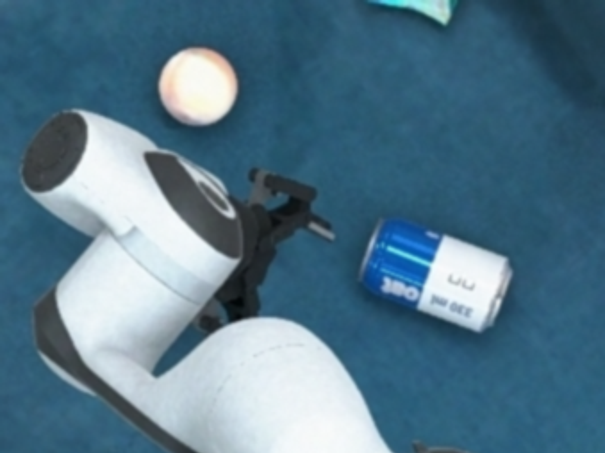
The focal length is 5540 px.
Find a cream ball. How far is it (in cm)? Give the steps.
Location: (182, 86)
Edge pixels: (159, 86), (237, 86)
Span in the image = 237 - 159 = 78 px
True span: about 6.4 cm
Distance = focal length * true span / span in the image = 5540 * 6.4 / 78 = 454.6 cm
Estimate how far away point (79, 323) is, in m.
4.187
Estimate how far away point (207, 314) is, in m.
4.398
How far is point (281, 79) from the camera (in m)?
4.599
